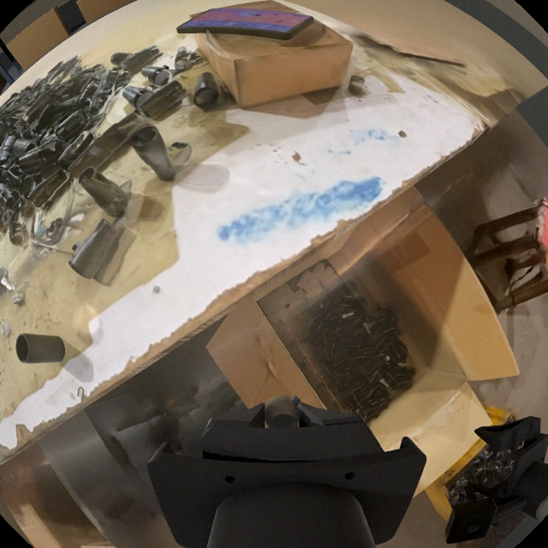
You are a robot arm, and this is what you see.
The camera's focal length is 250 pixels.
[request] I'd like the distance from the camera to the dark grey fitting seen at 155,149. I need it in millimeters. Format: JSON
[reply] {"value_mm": 151}
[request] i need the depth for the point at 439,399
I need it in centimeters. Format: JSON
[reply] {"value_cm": 40.5}
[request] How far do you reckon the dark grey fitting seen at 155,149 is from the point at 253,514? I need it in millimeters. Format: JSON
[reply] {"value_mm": 205}
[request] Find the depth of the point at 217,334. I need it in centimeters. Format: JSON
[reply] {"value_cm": 40.7}
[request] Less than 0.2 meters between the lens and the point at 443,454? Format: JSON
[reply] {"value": false}
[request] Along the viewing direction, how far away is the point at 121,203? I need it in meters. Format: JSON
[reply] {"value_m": 0.178}
